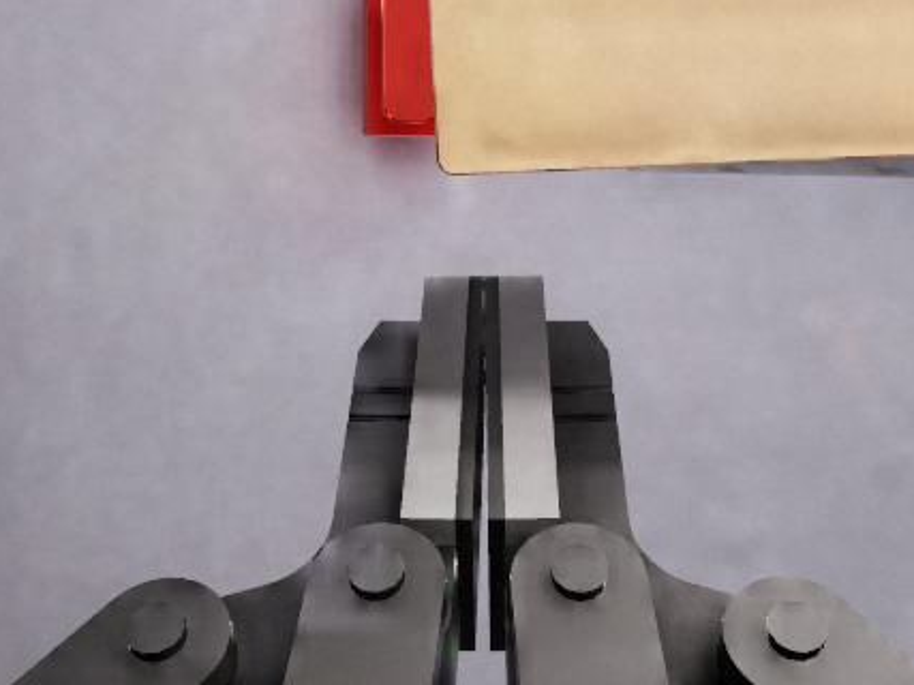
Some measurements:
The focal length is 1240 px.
Q1. Tell me the gap between the fingertips and the spot at (13, 407).
A1. 5.8 inches.

Q2. Which way is the spot at (416, 56) from the gripper, left or right?
A2. Left.

Q3. How far forward of the tool tip is the spot at (416, 56), along the tool axis?
A3. 4.2 inches.

